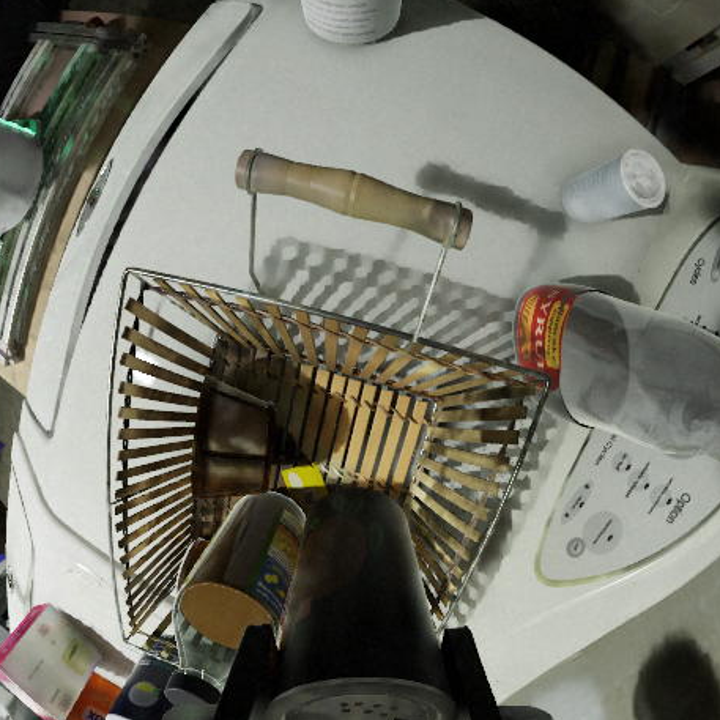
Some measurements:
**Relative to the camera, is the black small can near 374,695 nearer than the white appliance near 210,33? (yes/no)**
yes

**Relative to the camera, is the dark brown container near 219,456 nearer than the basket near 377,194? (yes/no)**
no

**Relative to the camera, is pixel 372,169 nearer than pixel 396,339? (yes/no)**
no

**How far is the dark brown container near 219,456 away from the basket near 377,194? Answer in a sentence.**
In the real scene, the dark brown container near 219,456 and the basket near 377,194 are separated by 6.9 in, point to point.

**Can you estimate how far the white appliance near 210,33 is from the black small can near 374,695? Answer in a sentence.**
The estimated distance from the white appliance near 210,33 to the black small can near 374,695 is 19.4 in.

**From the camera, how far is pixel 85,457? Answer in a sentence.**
Relative to the camera, pixel 85,457 sits at a depth of 12.5 in.

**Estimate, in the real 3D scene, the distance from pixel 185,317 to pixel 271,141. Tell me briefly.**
Straight-line distance, pixel 185,317 to pixel 271,141: 6.3 in.

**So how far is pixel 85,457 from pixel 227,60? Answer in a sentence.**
Measured in 3D, the distance from pixel 85,457 to pixel 227,60 is 15.8 in.

